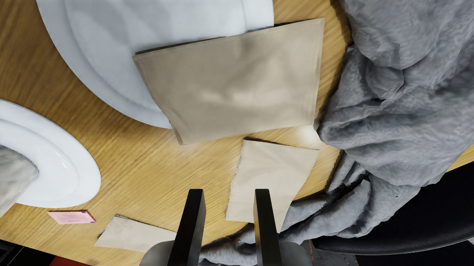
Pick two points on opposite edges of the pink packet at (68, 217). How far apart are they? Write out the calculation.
True span ≈ 6.1 cm
Opposite edges: (52, 218), (91, 217)
Apparent span = √((91 - 52)² + (218 - 217)²) = 39 px
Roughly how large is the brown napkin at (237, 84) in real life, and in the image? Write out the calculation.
True span ≈ 16.2 cm
Opposite edges: (153, 100), (320, 70)
Apparent span = √((320 - 153)² + (100 - 70)²) = 170 px
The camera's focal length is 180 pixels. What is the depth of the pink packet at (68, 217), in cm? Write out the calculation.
Distance from the camera = focal length · true span / apparent span = 180 · 6.1 / 39 = 28.2 cm
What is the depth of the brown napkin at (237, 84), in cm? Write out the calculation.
Distance from the camera = focal length · true span / apparent span = 180 · 16.2 / 170 = 17.2 cm
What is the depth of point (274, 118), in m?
0.202
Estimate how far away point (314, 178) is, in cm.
26.5
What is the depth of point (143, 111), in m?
0.190
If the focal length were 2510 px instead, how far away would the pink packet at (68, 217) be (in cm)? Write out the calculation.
Distance from the camera = focal length · true span / apparent span = 2510 · 6.1 / 39 = 392.6 cm
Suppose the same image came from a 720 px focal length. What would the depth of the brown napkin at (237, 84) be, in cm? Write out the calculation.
Distance from the camera = focal length · true span / apparent span = 720 · 16.2 / 170 = 68.6 cm
